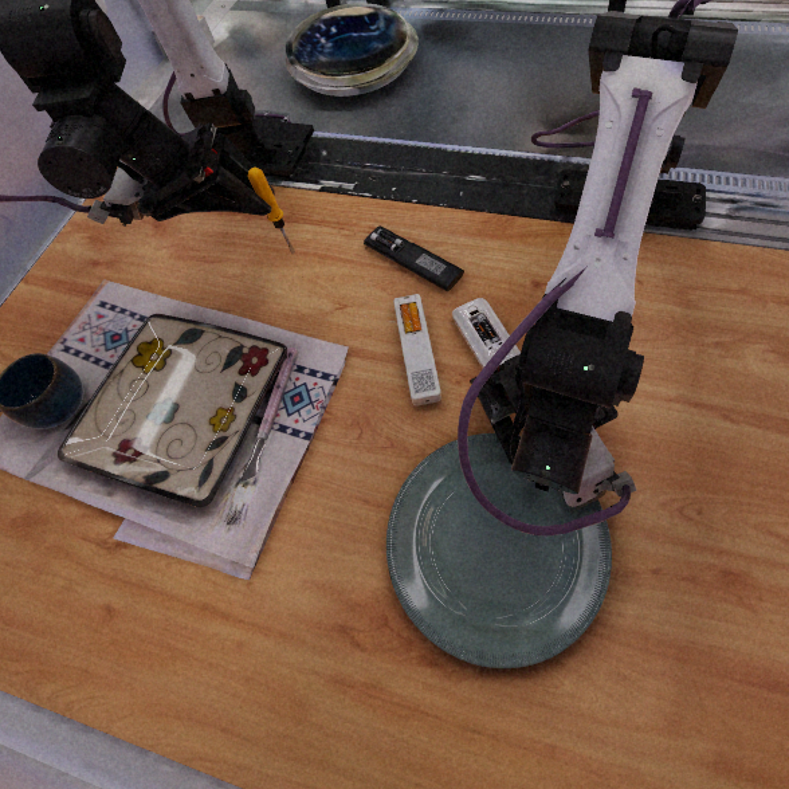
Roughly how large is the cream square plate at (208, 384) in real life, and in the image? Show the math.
Physical size ≈ 21.5 cm
Opposite edges: (130, 485), (211, 324)
Size in pixels = sqrt((211 - 130)^2 + (485 - 324)^2) = 180 px
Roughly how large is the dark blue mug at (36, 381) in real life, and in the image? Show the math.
Physical size ≈ 8.6 cm
Opposite edges: (18, 423), (49, 355)
Size in pixels = sqrt((49 - 18)^2 + (423 - 355)^2) = 75 px
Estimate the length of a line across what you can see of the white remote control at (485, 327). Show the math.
Physical size ≈ 4.9 cm
Opposite edges: (465, 340), (498, 320)
Size in pixels = sqrt((498 - 465)^2 + (340 - 320)^2) = 39 px
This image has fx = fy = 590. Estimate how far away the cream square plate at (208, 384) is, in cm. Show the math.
Depth = focal length * physical size / size in pixels = 590 * 21.5 / 180 = 70.5 cm
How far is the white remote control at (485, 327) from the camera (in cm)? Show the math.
Depth = focal length * physical size / size in pixels = 590 * 4.9 / 39 = 74.1 cm
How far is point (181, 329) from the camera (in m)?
0.776
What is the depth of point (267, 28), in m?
1.211
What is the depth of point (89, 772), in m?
0.540
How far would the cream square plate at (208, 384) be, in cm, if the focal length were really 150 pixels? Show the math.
Depth = focal length * physical size / size in pixels = 150 * 21.5 / 180 = 17.9 cm
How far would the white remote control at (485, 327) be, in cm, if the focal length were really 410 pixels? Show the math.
Depth = focal length * physical size / size in pixels = 410 * 4.9 / 39 = 51.5 cm
